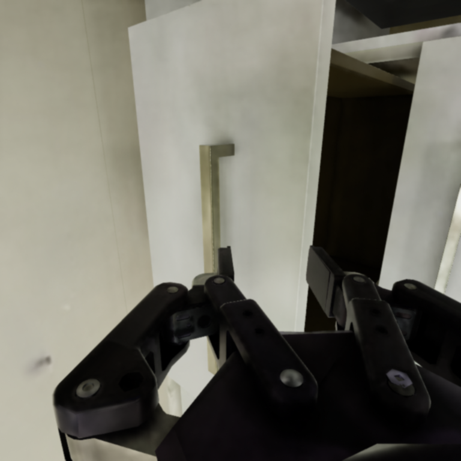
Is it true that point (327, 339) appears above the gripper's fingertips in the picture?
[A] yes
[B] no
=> [B] no
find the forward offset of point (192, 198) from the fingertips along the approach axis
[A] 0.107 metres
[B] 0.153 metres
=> [B] 0.153 metres
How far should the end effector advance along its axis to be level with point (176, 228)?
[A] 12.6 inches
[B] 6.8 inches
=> [B] 6.8 inches
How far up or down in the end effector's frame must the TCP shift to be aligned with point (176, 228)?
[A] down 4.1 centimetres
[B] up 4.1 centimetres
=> [A] down 4.1 centimetres
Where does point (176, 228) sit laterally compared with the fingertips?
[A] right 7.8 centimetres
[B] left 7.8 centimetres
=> [B] left 7.8 centimetres
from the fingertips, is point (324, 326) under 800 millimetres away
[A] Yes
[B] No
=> [A] Yes
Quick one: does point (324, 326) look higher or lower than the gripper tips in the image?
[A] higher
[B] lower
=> [B] lower
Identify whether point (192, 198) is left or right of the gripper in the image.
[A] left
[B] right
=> [A] left
